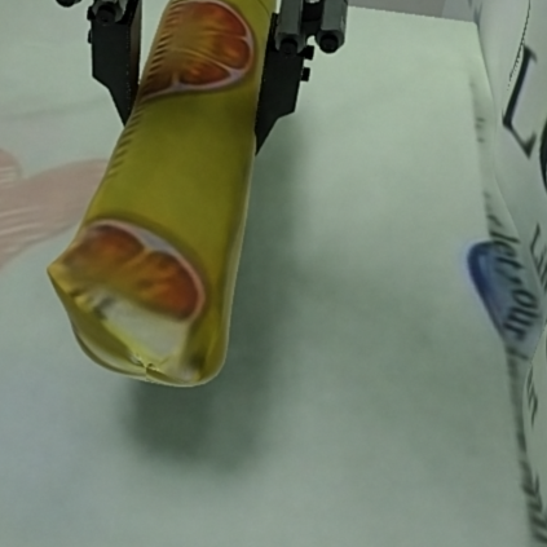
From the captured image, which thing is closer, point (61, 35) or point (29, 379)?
point (29, 379)

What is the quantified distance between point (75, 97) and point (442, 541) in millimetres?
266

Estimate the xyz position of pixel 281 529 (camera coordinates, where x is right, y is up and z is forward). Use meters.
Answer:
(0.003, -0.082, 0.334)

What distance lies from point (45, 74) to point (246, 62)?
0.14 meters

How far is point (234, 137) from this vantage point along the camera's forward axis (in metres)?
0.35

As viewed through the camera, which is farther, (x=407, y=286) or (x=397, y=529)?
(x=407, y=286)

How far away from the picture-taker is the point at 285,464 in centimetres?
35.1

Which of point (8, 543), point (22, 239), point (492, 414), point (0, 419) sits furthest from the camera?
point (22, 239)

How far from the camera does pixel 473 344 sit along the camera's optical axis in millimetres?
402

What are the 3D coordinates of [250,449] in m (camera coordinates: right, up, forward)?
(-0.008, -0.060, 0.354)

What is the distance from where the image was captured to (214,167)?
339mm

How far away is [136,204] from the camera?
1.042 ft

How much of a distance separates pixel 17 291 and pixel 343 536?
15.2 cm

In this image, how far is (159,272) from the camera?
305 mm

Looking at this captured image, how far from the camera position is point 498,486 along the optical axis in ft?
1.17

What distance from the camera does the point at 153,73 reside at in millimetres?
373

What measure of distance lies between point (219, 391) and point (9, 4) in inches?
10.47
